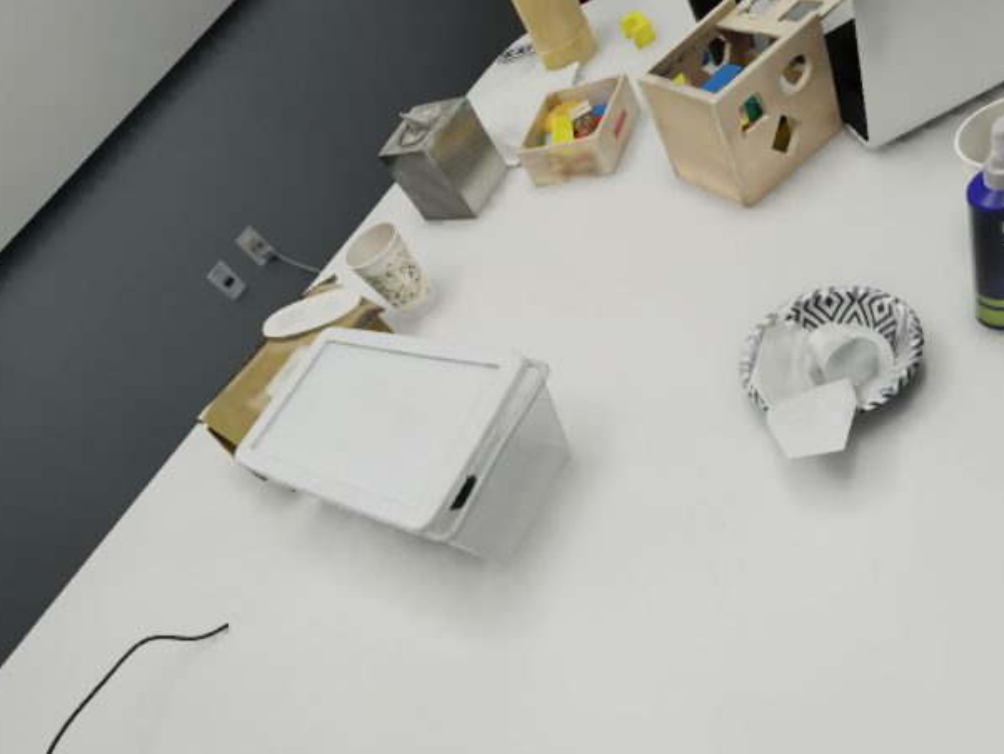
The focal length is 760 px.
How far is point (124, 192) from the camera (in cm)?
189.5
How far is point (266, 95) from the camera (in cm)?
207.5
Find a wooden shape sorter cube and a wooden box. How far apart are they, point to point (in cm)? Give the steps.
Wooden shape sorter cube: at (726, 162), depth: about 82.7 cm
Wooden box: at (542, 167), depth: about 106.3 cm
Offset in the image plane: about 20.7 cm
Depth offset = 106.3 - 82.7 = 23.6 cm
Total distance = sqrt(offset in the image plane^2 + depth offset^2) = sqrt(20.7^2 + 23.6^2) = 31.4 cm
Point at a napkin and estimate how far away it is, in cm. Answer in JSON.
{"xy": [791, 381], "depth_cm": 67.9}
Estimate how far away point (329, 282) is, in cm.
107.4
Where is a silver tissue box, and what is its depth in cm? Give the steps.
Pixel: (457, 184)
Edge pixels: (405, 193), (486, 132)
Size in pixels = sqrt((486 - 405)^2 + (193 - 132)^2) = 101 px
True size: about 15.2 cm
Distance from the camera = focal length * true size / size in pixels = 760 * 15.2 / 101 = 114.4 cm
